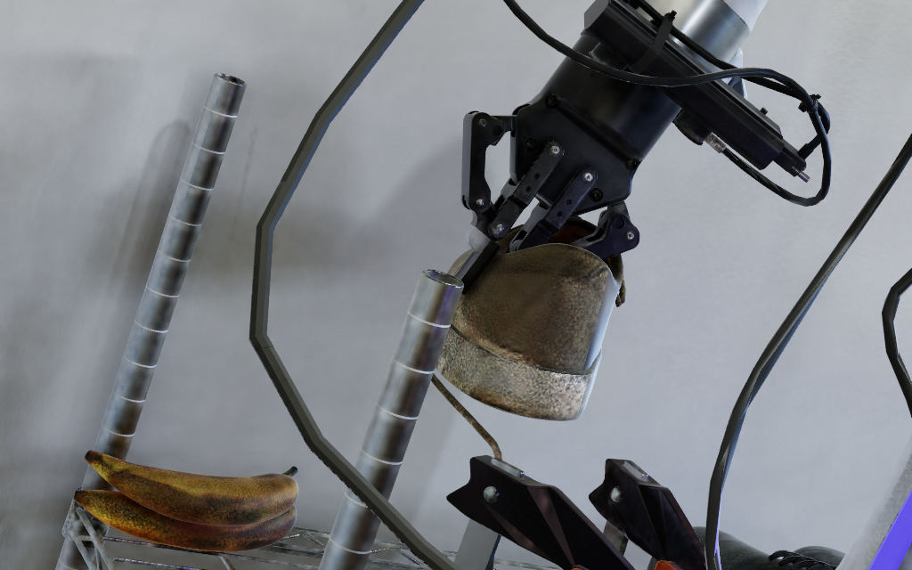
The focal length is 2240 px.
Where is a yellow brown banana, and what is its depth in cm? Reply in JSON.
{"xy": [214, 502], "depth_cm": 146.4}
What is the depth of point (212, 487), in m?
1.466
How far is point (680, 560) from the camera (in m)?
1.039
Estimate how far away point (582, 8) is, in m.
1.582
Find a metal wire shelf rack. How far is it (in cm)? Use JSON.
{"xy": [195, 169], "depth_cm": 145.0}
